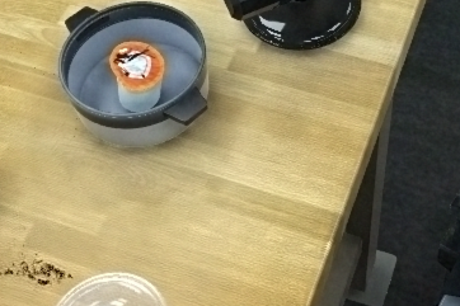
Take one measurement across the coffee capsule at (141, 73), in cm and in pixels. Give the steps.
True size ≈ 4.1 cm
Opposite edges: (117, 80), (165, 68)
Size in pixels = √((165 − 117)² + (80 − 68)²) = 49 px
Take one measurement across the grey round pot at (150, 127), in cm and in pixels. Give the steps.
True size ≈ 12.4 cm
Opposite edges: (58, 74), (208, 74)
Size in pixels = 208 − 58 = 150 px
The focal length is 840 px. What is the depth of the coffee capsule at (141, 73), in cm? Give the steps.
Depth = focal length × true size / size in pixels = 840 × 4.1 / 49 = 70.3 cm
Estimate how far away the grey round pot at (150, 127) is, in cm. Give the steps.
Depth = focal length × true size / size in pixels = 840 × 12.4 / 150 = 69.4 cm
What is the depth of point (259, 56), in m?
0.80
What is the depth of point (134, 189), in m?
0.71
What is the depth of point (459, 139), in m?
1.58
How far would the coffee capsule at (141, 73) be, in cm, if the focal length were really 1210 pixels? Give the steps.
Depth = focal length × true size / size in pixels = 1210 × 4.1 / 49 = 101.2 cm
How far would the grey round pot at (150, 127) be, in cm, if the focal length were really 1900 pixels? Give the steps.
Depth = focal length × true size / size in pixels = 1900 × 12.4 / 150 = 157.1 cm
